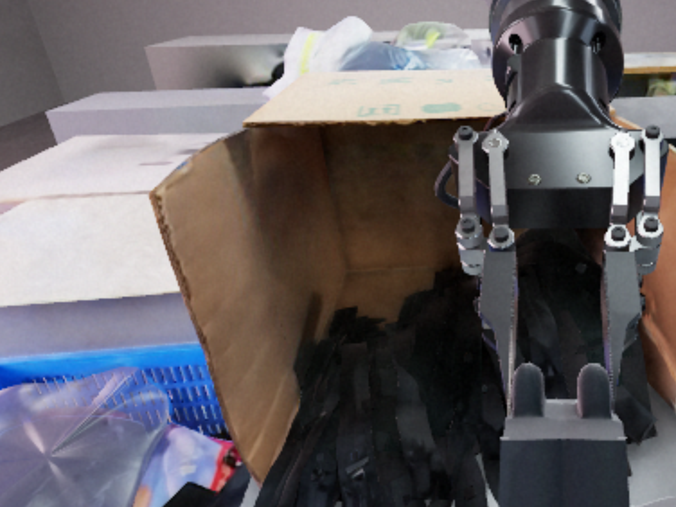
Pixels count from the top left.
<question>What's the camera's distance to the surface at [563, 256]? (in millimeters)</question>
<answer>631</answer>
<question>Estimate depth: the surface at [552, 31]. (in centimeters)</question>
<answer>25.3</answer>
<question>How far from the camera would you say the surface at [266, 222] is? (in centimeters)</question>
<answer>68.2</answer>
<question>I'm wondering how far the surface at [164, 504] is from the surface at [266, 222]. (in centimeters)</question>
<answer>61.2</answer>
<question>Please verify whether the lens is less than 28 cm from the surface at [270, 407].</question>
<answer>no</answer>
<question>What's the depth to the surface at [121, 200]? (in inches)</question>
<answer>59.5</answer>
